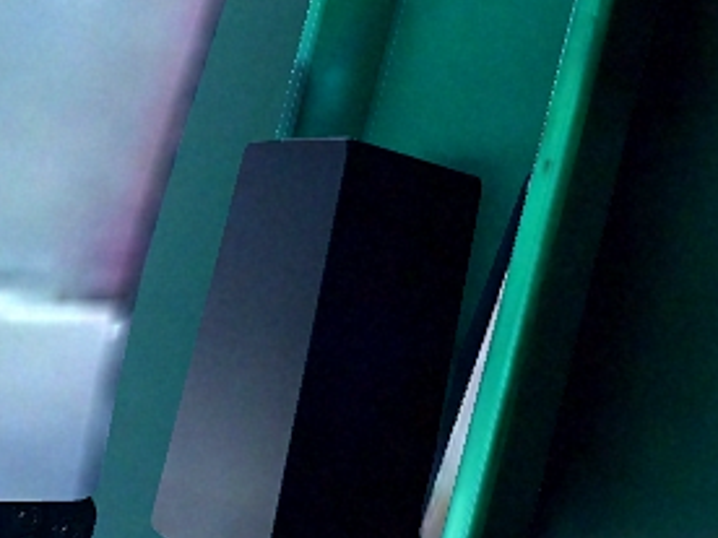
### I'd like to know the distance between the spot at (102, 152) and the spot at (638, 328).
[A] 68 centimetres
[B] 11 centimetres
[C] 37 centimetres
[D] 20 centimetres
D

### I'd like to know the distance between the spot at (409, 201) and the spot at (693, 396).
[A] 13 centimetres
[B] 24 centimetres
A

### I'd like to know the distance between the spot at (3, 313) and the spot at (300, 489).
[A] 10 centimetres
[B] 23 centimetres
B

### From the camera, how far is the spot at (3, 313)?
[A] 65 centimetres
[B] 25 centimetres
[C] 16 centimetres
[D] 41 centimetres
B

